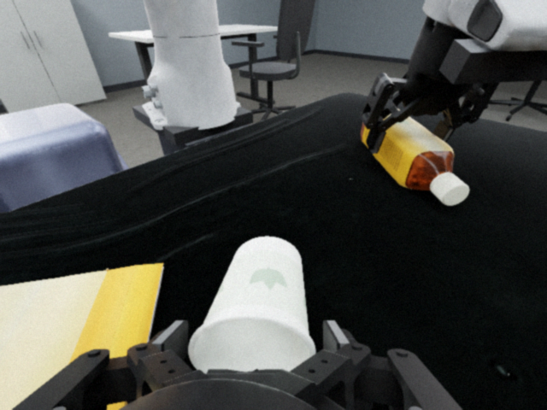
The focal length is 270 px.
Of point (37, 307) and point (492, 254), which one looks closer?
point (37, 307)

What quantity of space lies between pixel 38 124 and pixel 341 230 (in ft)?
1.786

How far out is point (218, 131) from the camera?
1.663ft

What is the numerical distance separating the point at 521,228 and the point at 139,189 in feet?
1.486

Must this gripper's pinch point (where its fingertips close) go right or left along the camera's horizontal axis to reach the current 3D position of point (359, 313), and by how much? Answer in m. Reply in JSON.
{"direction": "right", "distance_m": 0.079}

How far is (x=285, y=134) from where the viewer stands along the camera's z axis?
1.631 feet

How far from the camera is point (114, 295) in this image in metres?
0.216

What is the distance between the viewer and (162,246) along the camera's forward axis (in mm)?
270

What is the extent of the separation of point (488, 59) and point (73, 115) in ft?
2.038

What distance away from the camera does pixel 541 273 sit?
0.784 feet

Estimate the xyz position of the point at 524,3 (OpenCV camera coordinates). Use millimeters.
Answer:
(180, -144, 190)

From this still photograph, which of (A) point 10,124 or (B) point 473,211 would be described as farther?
(A) point 10,124

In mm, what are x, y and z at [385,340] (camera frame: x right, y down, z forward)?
(81, 98, 193)

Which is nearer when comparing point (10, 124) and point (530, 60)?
point (530, 60)

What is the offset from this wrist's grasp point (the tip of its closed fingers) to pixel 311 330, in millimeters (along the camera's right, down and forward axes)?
(40, 11, 26)

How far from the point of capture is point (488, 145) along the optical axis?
45.2 centimetres

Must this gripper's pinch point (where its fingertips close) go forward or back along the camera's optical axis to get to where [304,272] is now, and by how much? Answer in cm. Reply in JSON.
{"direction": "forward", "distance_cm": 6.9}

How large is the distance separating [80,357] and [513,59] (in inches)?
13.53

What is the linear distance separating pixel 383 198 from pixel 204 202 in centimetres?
22.3

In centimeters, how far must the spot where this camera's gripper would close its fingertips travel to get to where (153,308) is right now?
8.8

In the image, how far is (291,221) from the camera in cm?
29.9

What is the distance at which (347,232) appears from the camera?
28.3 cm

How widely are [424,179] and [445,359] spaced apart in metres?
0.198

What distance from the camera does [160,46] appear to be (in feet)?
1.386

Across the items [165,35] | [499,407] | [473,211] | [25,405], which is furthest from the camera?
[165,35]

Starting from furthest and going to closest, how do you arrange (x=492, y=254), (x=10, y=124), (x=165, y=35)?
1. (x=10, y=124)
2. (x=165, y=35)
3. (x=492, y=254)

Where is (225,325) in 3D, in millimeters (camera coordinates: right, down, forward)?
(-34, 85, 188)
